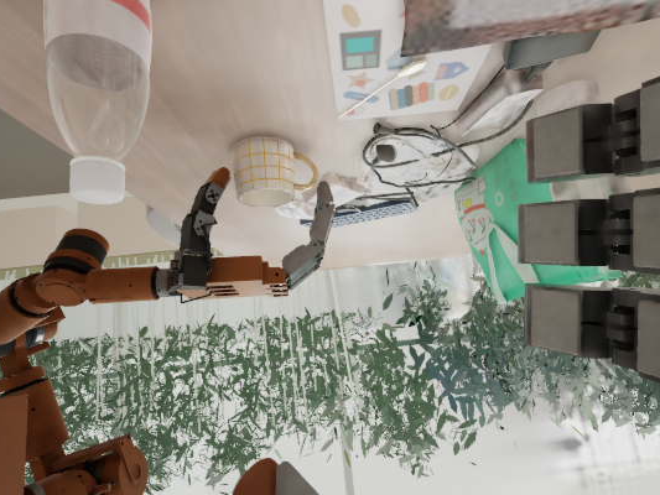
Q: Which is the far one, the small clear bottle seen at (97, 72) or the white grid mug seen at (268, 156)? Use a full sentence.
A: Between the small clear bottle seen at (97, 72) and the white grid mug seen at (268, 156), the one lying at greater depth is the white grid mug.
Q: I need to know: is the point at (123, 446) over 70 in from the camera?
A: no
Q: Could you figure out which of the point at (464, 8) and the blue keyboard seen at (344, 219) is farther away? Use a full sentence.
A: Between the point at (464, 8) and the blue keyboard seen at (344, 219), the greater distance from the camera belongs to the blue keyboard seen at (344, 219).
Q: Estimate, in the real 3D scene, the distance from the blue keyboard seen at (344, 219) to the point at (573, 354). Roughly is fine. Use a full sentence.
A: From the blue keyboard seen at (344, 219) to the point at (573, 354) it is 32 in.
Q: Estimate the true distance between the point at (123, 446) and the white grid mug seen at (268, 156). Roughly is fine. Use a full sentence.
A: distance from the point at (123, 446) to the white grid mug seen at (268, 156) is roughly 24 in
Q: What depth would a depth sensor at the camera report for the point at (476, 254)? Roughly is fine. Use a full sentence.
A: The distance from the camera to the point at (476, 254) is 31 in.
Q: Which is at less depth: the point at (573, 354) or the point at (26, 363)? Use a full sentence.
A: Of the point at (573, 354) and the point at (26, 363), nearest the camera position is the point at (573, 354).
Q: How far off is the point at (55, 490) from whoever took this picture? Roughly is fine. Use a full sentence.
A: The camera is separated from the point at (55, 490) by 25 in.
